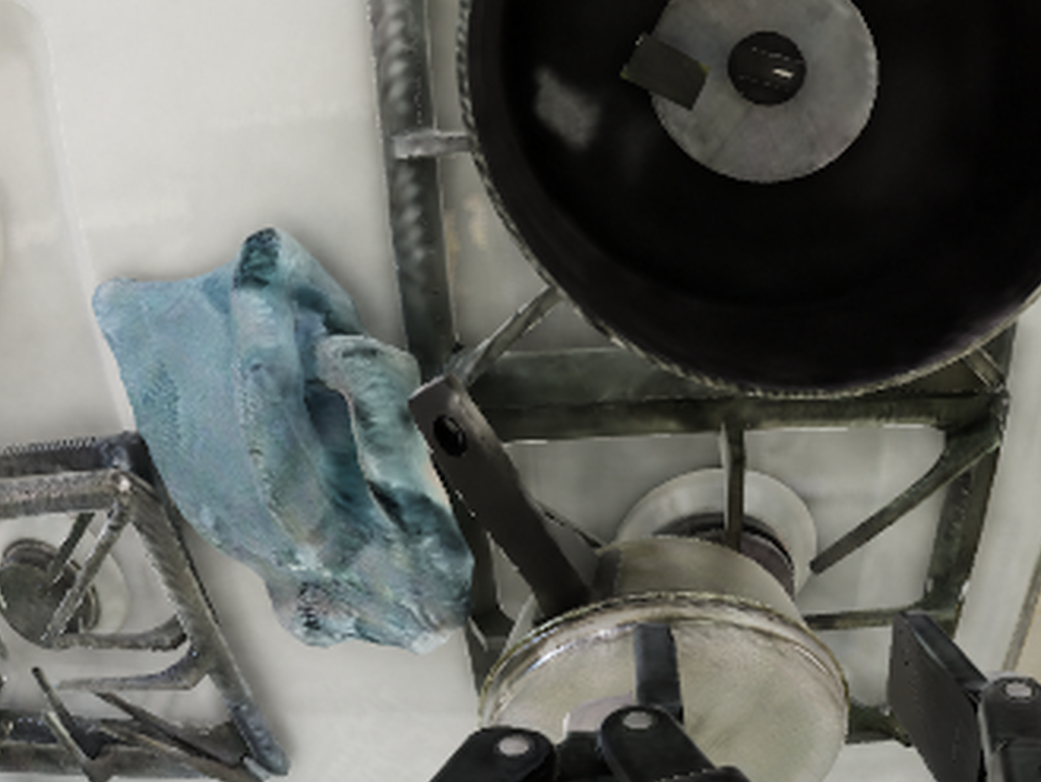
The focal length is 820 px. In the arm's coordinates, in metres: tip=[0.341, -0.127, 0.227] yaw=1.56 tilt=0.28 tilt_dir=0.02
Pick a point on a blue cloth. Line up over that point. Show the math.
Blue cloth: at (292, 482)
Where the gripper would land: (682, 316)
Gap right in the picture: about -0.158 m
Gap up in the picture: about -0.030 m
Picture right, in the arm's axes = (cos(yaw), sin(yaw)) = (cos(1.56), sin(1.56)) = (0.011, 1.000)
Picture up, in the arm's axes = (-sin(yaw), cos(yaw)) = (-1.000, 0.011)
Move = gap right * picture right + gap up * picture up = -0.158 * (0.011, 1.000) + (-0.030) * (-1.000, 0.011) = (0.028, -0.158) m
New position = tip + move = (0.341, -0.127) + (0.028, -0.158) = (0.369, -0.285) m
Distance to move = sqrt(0.028^2 + (-0.158)^2) = 0.160 m
Lined up before the move (within 0.02 m)? 0.160 >= 0.02, so no
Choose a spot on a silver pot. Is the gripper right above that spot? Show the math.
Silver pot: at (675, 574)
Where the gripper would land: (682, 316)
Gap right in the picture: about -0.011 m
Gap up in the picture: about -0.074 m
Picture right, in the arm's axes = (cos(yaw), sin(yaw)) = (cos(1.56), sin(1.56)) = (0.011, 1.000)
Picture up, in the arm's axes = (-sin(yaw), cos(yaw)) = (-1.000, 0.011)
Move = gap right * picture right + gap up * picture up = -0.011 * (0.011, 1.000) + (-0.074) * (-1.000, 0.011) = (0.074, -0.012) m
New position = tip + move = (0.341, -0.127) + (0.074, -0.012) = (0.415, -0.139) m
Distance to move = sqrt(0.074^2 + (-0.012)^2) = 0.075 m
Lined up (within 0.02 m)? 0.075 >= 0.02, so no
